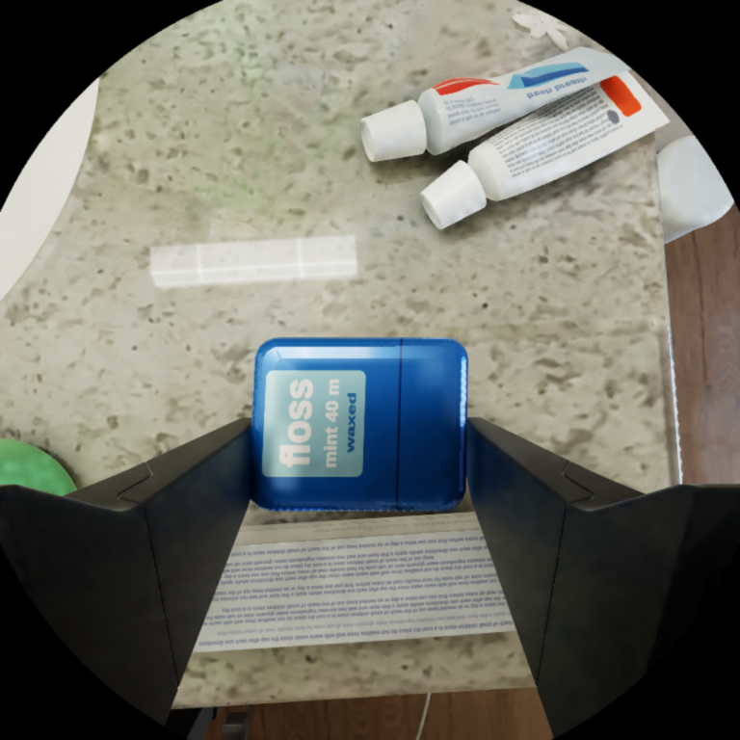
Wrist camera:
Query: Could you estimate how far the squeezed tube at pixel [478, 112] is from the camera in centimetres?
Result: 16.6 cm
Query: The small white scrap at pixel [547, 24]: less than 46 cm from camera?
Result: yep
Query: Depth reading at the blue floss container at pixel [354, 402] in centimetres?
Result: 10.7 cm
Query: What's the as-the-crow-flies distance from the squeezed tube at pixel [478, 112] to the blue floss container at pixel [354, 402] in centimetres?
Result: 12.3 cm
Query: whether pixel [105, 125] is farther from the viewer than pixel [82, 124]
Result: nope
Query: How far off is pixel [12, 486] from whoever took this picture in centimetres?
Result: 4.6 cm
